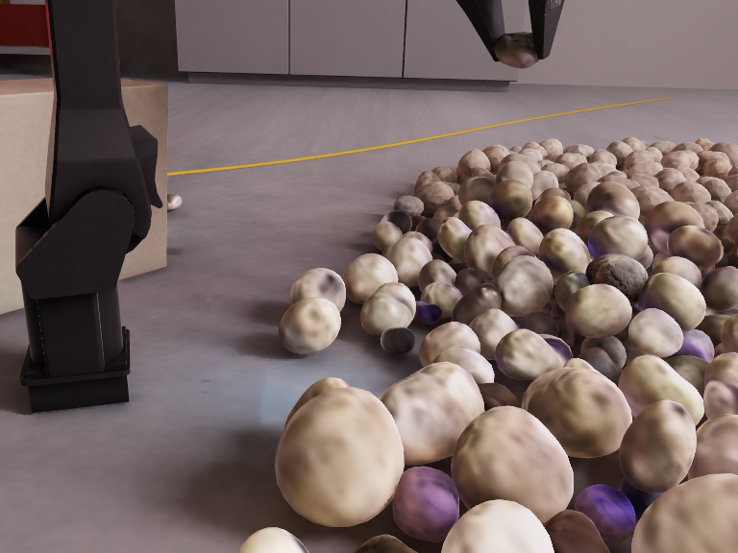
Could you work out the distance between the spot at pixel (583, 122) and the spot at pixel (146, 426)?
a) 163.6cm
b) 285.8cm
c) 499.3cm
Answer:
a
Could you work out the distance between the spot at pixel (586, 133) and the spot at pixel (319, 302)?
a) 247.1cm
b) 67.8cm
c) 471.7cm
d) 129.5cm
Answer:
d
Could you work out the distance between the spot at pixel (691, 292) and the spot at pixel (235, 155)?
a) 294.1cm
b) 165.6cm
c) 93.2cm
d) 52.5cm
Answer:
c
I'm trying to figure out if the spot at pixel (691, 292) or the spot at pixel (96, 224) is closer to the camera. Which?
a) the spot at pixel (96, 224)
b) the spot at pixel (691, 292)
Answer:
a
distance from camera to the spot at pixel (319, 302)?
a) 51.5cm
b) 27.8cm
Answer:
a
